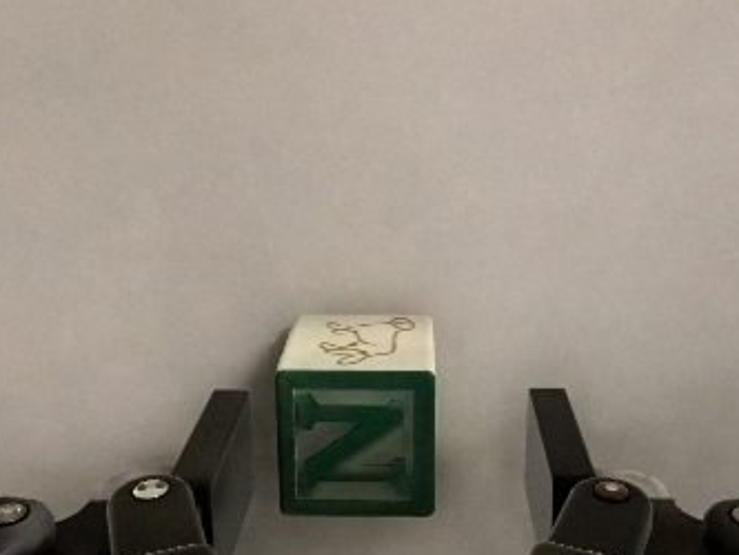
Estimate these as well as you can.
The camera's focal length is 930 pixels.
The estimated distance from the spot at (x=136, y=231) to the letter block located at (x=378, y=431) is 6.7 cm.
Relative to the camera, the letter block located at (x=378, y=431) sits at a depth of 17.3 cm.
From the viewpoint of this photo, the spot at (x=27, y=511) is 13.5 cm away.
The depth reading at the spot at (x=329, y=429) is 17.5 cm.
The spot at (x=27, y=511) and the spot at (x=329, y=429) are 5.7 cm apart.
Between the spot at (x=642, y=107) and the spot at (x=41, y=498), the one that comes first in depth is the spot at (x=642, y=107).
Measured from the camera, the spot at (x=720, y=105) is 18.2 cm away.
